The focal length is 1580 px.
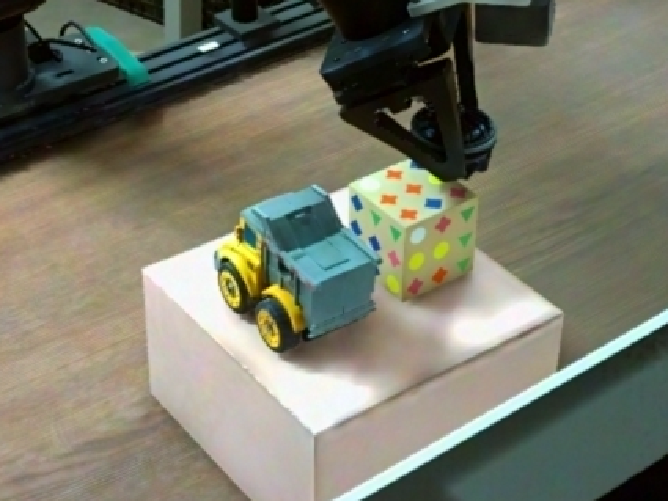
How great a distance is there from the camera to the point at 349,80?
2.842 ft

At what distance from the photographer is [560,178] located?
4.045ft

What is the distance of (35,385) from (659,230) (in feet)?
1.550

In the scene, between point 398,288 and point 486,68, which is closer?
point 398,288

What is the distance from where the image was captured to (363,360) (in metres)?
0.897

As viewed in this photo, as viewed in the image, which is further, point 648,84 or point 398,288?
point 648,84

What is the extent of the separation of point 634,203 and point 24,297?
0.461 meters

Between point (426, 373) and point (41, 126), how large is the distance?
0.497m

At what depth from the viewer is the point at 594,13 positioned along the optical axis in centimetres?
145.2

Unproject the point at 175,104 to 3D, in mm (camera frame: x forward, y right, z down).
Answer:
(1312, -131, -121)

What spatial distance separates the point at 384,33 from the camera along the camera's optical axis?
868mm

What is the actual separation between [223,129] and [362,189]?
36.6 centimetres

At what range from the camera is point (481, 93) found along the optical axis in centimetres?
133.4

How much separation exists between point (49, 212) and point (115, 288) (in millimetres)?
108

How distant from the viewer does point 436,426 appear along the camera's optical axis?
2.993 ft

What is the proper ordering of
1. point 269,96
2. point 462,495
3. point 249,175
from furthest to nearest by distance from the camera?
point 269,96 → point 249,175 → point 462,495

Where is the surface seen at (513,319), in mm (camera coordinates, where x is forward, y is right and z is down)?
(929, 105, 41)

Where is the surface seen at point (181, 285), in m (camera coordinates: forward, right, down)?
(0.950, -0.091, 0.021)

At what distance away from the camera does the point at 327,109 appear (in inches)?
51.57

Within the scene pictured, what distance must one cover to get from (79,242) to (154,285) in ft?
0.708

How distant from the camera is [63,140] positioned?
49.74 inches

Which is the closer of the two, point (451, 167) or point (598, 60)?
point (451, 167)

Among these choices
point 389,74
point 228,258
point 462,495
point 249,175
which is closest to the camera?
point 462,495
